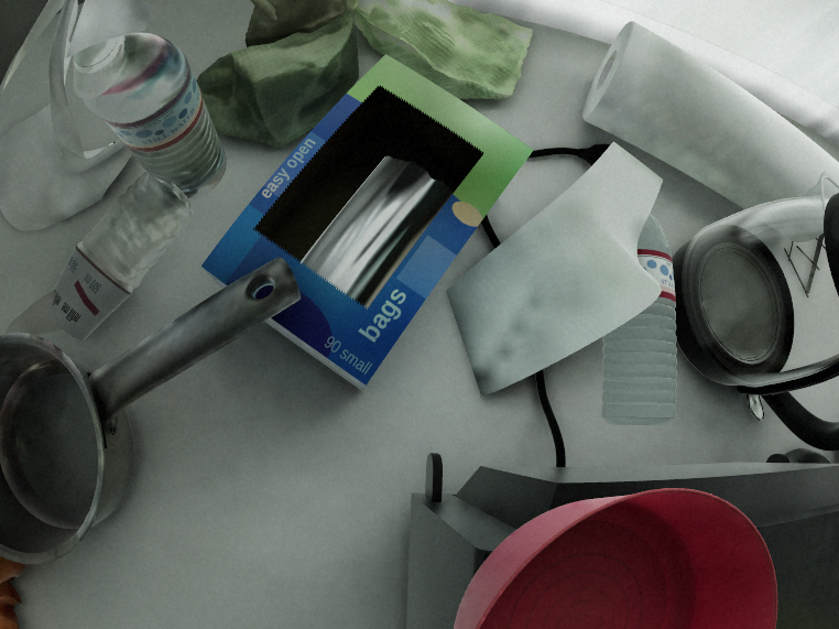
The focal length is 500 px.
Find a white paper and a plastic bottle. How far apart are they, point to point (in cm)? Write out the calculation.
White paper: pixel (553, 272), depth ≈ 36.8 cm
Plastic bottle: pixel (652, 349), depth ≈ 35.2 cm
Difference in the image plane ≈ 9.3 cm
Depth difference = 36.8 - 35.2 = 1.6 cm
Total distance = sqrt(difference in the image plane^2 + depth difference^2) = sqrt(9.3^2 + 1.6^2) = 9.4 cm
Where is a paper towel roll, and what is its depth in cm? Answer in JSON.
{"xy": [748, 139], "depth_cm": 35.8}
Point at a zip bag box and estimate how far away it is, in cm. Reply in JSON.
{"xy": [367, 166], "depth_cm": 38.4}
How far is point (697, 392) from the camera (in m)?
0.425
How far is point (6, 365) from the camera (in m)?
0.265
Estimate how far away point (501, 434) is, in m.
0.382
